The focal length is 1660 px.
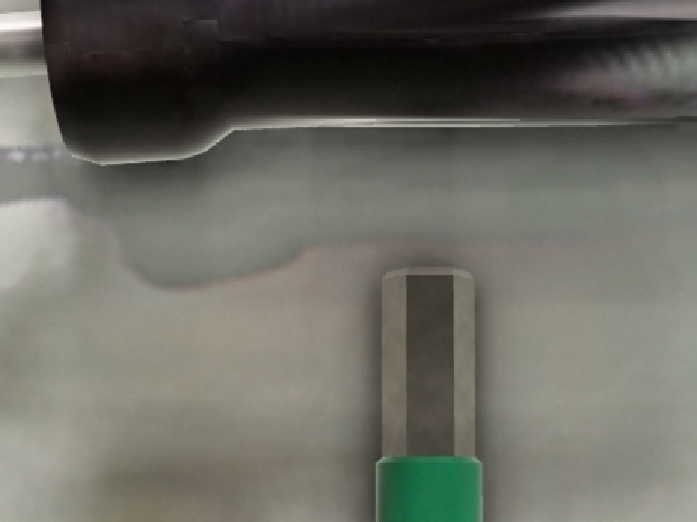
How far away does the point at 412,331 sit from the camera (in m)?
0.160

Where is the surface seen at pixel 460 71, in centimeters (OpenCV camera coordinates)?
(1.0, -1.7, 15.0)

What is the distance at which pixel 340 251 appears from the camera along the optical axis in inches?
6.67

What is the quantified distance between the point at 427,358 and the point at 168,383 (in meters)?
0.027

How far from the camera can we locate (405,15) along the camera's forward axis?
5.88 inches

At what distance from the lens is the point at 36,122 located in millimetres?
171

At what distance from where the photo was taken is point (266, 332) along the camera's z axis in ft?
0.552

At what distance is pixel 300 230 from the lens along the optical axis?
170 millimetres

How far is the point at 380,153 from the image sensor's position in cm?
17.1

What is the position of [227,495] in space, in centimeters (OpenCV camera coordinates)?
(-1.2, 2.4, 16.6)

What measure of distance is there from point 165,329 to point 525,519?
1.62 inches

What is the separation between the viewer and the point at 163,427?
0.167 metres

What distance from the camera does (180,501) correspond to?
0.544ft

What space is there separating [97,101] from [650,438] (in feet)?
0.211

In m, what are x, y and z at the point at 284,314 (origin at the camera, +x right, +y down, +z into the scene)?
(-0.007, 0.005, 0.168)
